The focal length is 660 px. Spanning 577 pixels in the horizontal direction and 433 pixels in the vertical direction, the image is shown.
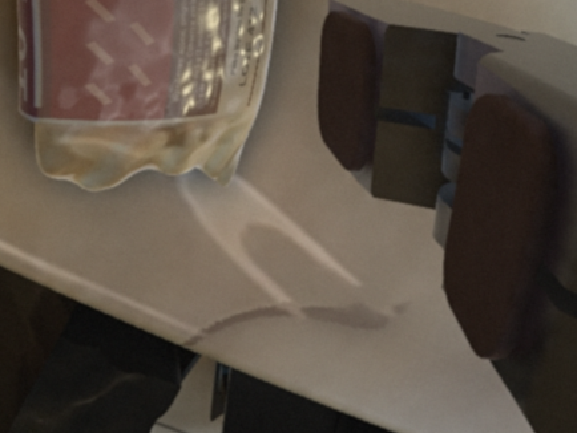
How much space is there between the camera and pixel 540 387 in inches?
2.70

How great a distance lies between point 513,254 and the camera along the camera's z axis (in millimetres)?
70

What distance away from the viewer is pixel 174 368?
76.4cm

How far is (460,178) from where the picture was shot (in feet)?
0.28

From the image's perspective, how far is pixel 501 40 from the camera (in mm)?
98

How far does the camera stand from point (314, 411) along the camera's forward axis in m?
0.96

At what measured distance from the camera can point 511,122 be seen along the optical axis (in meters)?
0.07

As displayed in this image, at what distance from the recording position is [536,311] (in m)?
0.07

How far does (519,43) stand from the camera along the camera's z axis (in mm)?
97
